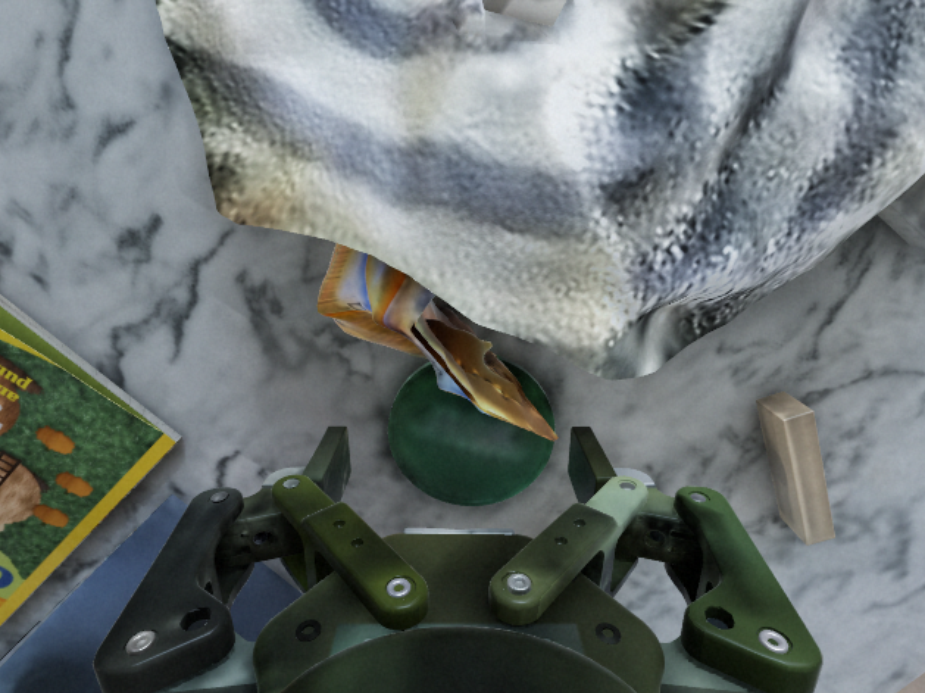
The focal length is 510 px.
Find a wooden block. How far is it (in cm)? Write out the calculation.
Position in the image: (778, 421)
Edge pixels: (781, 391), (812, 544)
Size in the image = √((812 - 781)² + (544 - 391)²) = 156 px
Actual size ≈ 8.1 cm
Depth = focal length × actual size / size in the image = 510 × 8.1 / 156 = 26.5 cm
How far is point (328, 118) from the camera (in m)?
0.168
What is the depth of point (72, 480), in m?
0.269
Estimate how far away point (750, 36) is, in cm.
15.4
